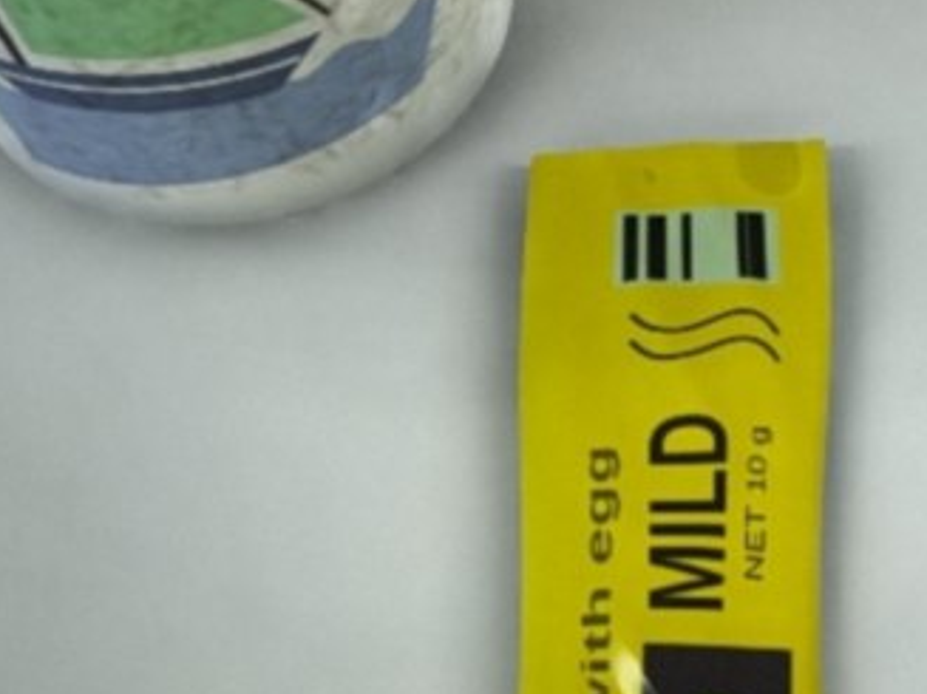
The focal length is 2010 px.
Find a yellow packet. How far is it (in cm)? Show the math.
Location: (676, 559)
Endpoints: (522, 580), (818, 583)
Size in the image = √((818 - 522)² + (583 - 580)²) = 296 px
True size ≈ 2.6 cm
Depth = focal length · true size / size in the image = 2010 · 2.6 / 296 = 17.7 cm
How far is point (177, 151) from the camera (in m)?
0.19
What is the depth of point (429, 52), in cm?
19.5
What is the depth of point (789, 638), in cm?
17.5
